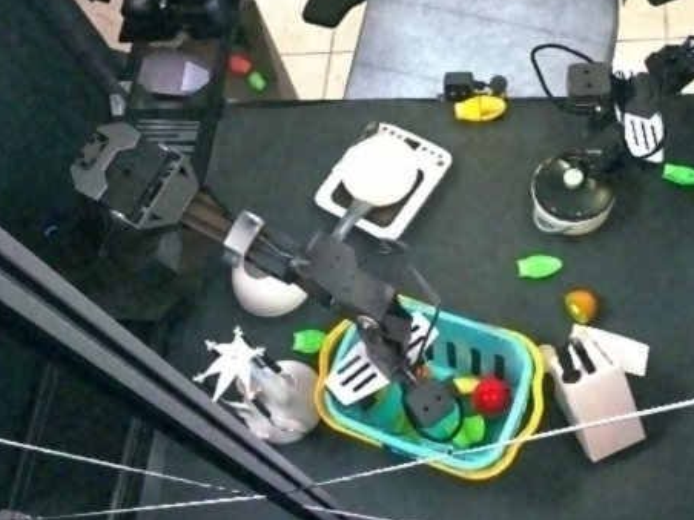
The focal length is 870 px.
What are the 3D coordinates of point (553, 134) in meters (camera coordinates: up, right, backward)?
(0.196, 0.321, -1.345)

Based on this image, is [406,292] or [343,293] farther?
[406,292]

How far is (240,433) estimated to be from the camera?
1.483 feet

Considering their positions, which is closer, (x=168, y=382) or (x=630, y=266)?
(x=168, y=382)

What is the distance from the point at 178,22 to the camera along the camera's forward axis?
1581mm

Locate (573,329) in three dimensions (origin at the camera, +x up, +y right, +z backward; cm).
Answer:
(-9.6, 31.4, -119.9)

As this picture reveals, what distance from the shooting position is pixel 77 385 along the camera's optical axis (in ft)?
4.387

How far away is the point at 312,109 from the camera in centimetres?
146.5

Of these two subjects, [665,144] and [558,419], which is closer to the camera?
[558,419]

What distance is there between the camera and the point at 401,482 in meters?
1.167

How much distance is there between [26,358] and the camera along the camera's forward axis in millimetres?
1390

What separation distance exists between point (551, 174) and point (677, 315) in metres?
0.261

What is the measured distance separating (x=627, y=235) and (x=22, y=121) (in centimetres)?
91.6

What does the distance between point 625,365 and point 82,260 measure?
0.811 metres

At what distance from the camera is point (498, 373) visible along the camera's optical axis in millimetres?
1202

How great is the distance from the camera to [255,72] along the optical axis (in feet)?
5.720

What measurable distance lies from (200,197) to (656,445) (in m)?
0.660
